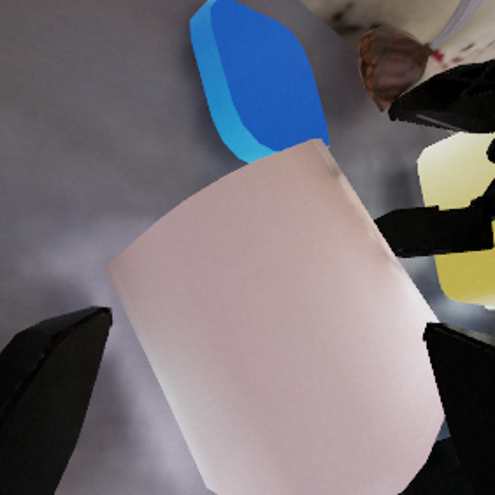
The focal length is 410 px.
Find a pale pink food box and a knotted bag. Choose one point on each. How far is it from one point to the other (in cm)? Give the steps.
Pale pink food box: pixel (313, 315), depth ~ 12.9 cm
Knotted bag: pixel (401, 55), depth ~ 37.2 cm
Difference across the image ~ 24.7 cm
Depth difference = 37.2 - 12.9 = 24.3 cm
Total distance = sqrt(difference across the image**2 + depth difference**2) = sqrt(24.7**2 + 24.3**2) = 34.6 cm
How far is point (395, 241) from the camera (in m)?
0.227
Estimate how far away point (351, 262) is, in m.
0.147
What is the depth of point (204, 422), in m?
0.158
